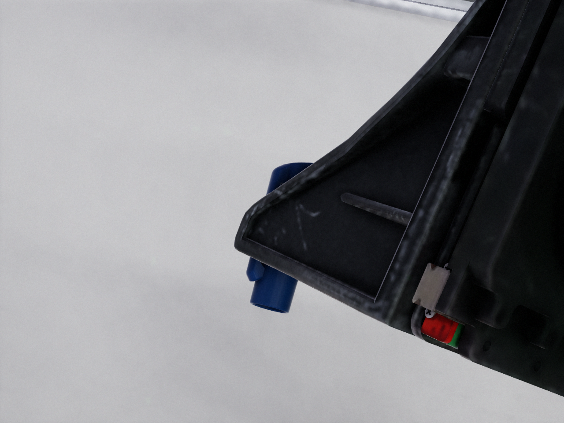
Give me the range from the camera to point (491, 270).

10.8 inches

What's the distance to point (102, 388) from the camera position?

23.7 inches

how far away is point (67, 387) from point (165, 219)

3.4 inches

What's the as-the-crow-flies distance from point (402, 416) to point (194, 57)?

7.5 inches

